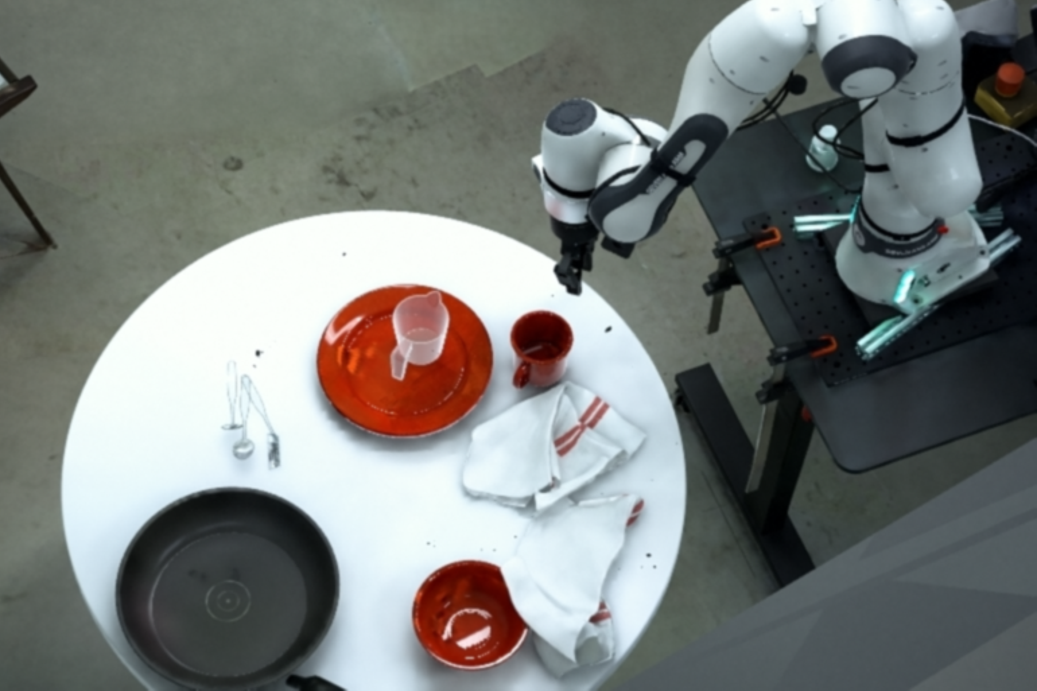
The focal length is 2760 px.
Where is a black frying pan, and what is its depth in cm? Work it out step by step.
Location: (253, 579)
Opposite edges: (115, 588), (339, 588)
Apparent size = 339 - 115 = 224 px
Physical size: about 31.4 cm
Distance = focal length * physical size / apparent size = 2760 * 31.4 / 224 = 386.9 cm
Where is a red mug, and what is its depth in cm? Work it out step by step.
Location: (543, 338)
Opposite edges: (541, 310), (543, 386)
Apparent size = sqrt((543 - 541)^2 + (386 - 310)^2) = 76 px
Physical size: about 11.4 cm
Distance = focal length * physical size / apparent size = 2760 * 11.4 / 76 = 414.0 cm
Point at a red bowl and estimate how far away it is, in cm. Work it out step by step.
Location: (489, 632)
Opposite edges: (441, 567), (491, 668)
Apparent size = sqrt((491 - 441)^2 + (668 - 567)^2) = 113 px
Physical size: about 16.4 cm
Distance = focal length * physical size / apparent size = 2760 * 16.4 / 113 = 400.6 cm
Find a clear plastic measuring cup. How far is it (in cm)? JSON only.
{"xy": [420, 348], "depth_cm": 404.0}
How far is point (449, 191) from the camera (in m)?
5.149
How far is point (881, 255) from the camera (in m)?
3.941
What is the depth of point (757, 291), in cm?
409.8
